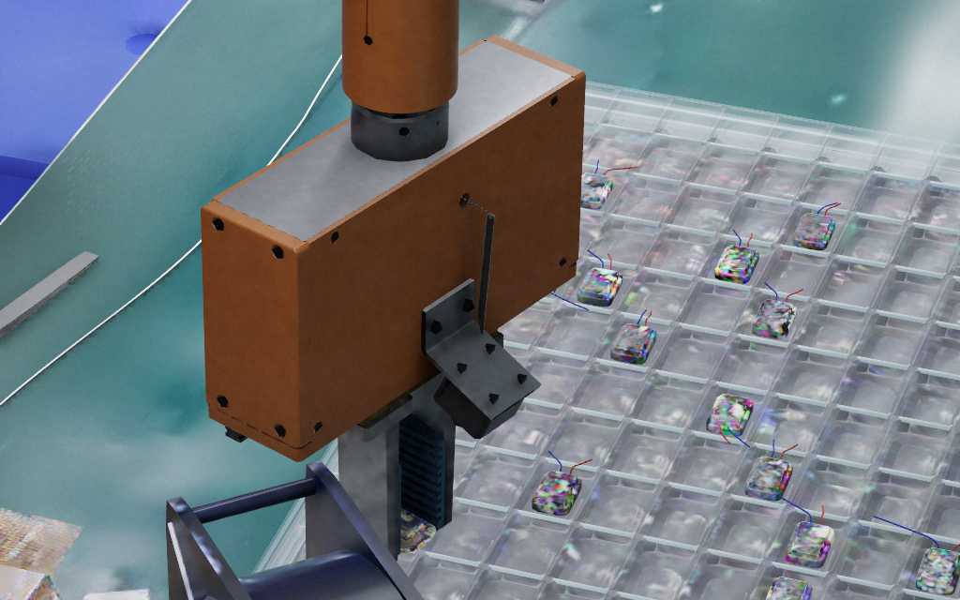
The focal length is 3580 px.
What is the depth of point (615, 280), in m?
1.50
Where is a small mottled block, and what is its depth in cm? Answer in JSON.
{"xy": [776, 326], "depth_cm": 147.1}
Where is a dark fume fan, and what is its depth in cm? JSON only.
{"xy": [337, 538], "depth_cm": 115.9}
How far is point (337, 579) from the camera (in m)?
1.12
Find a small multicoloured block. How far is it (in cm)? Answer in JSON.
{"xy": [811, 234], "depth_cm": 153.0}
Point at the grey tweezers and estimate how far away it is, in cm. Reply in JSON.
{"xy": [50, 289], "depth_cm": 152.4}
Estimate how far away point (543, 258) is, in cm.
130.7
